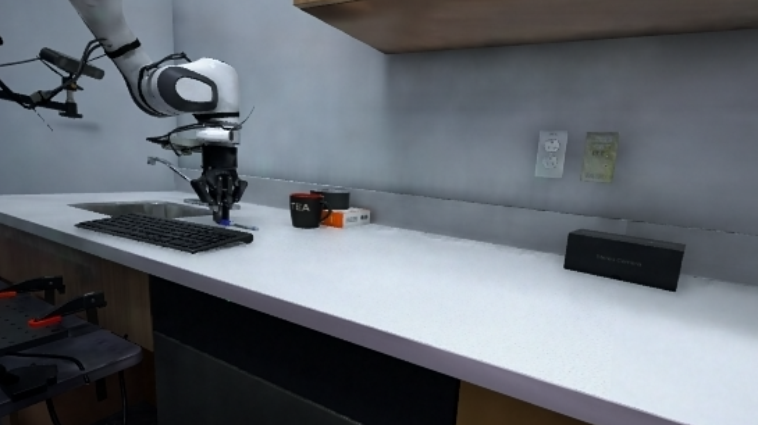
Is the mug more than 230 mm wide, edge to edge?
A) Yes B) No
B
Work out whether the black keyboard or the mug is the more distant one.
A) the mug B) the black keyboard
A
